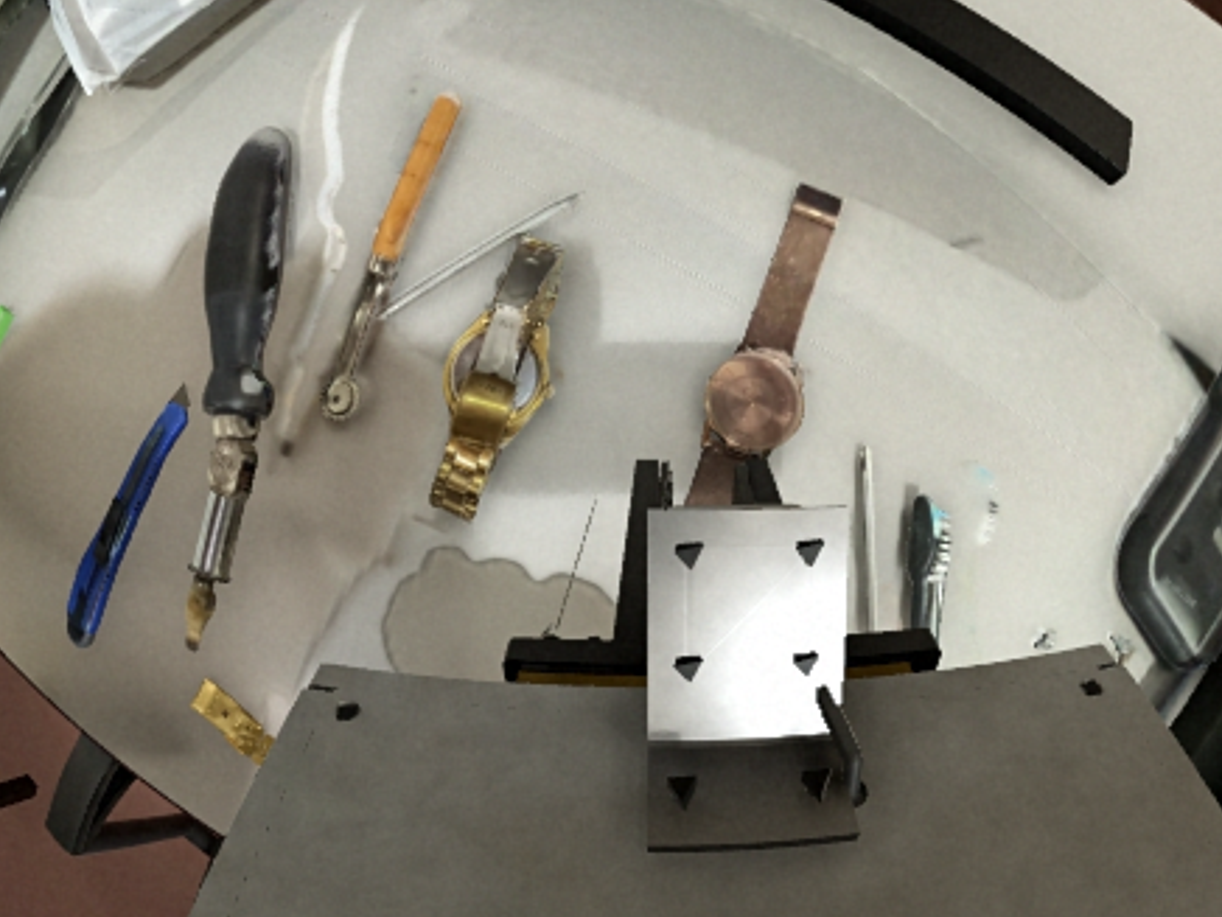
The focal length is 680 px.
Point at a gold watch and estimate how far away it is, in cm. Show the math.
Position in the image: (483, 413)
Endpoints: (431, 483), (560, 280)
Span in the image = sqrt((560 - 431)^2 + (483 - 280)^2) = 241 px
Physical span ≈ 9.3 cm
Distance = focal length * physical span / span in the image = 680 * 9.3 / 241 = 26.2 cm
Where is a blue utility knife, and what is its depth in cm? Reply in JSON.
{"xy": [116, 542], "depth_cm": 21.9}
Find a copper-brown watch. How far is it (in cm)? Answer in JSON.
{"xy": [744, 419], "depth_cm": 25.1}
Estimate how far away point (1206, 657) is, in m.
0.226
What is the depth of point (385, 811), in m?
0.073
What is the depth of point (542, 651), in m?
0.110
